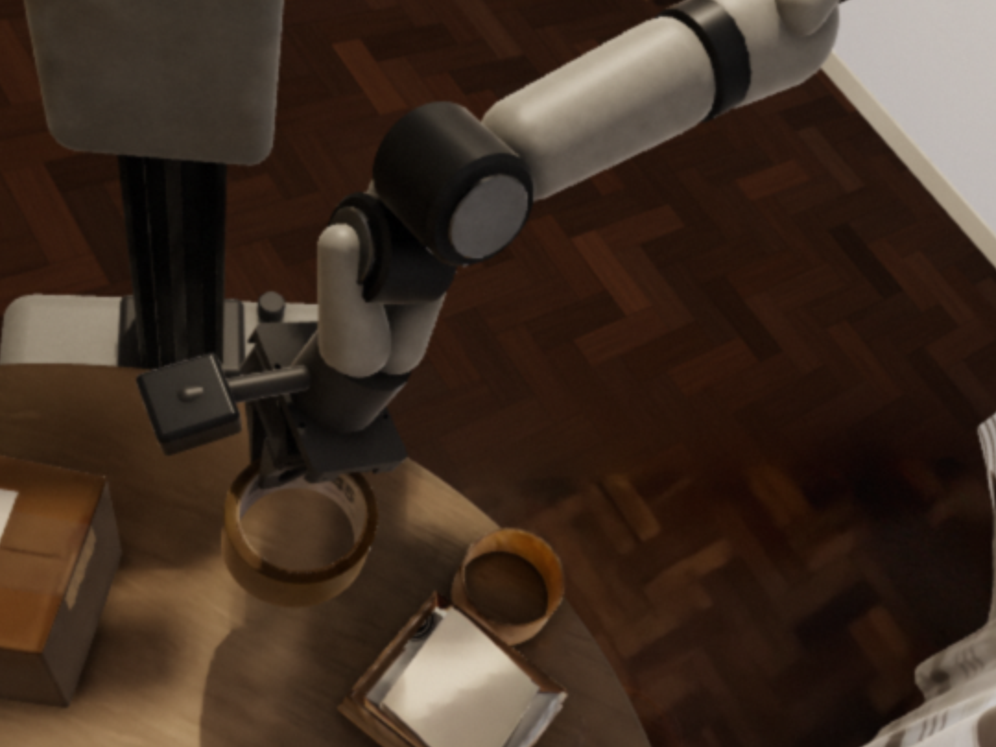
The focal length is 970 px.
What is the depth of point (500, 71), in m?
2.19
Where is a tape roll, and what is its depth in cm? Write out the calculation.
Position in the image: (521, 541)
Edges: (468, 548), (553, 612)
Span in the image = √((553 − 468)² + (612 − 548)²) = 106 px
Real span ≈ 8.4 cm
Distance from the camera = focal length × real span / span in the image = 970 × 8.4 / 106 = 76.9 cm
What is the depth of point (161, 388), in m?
0.50
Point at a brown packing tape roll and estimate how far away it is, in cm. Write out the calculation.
Position in the image: (362, 498)
Edges: (223, 525), (370, 546)
Span in the image = √((370 − 223)² + (546 − 525)²) = 148 px
Real span ≈ 8.9 cm
Distance from the camera = focal length × real span / span in the image = 970 × 8.9 / 148 = 58.3 cm
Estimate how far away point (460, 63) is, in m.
2.16
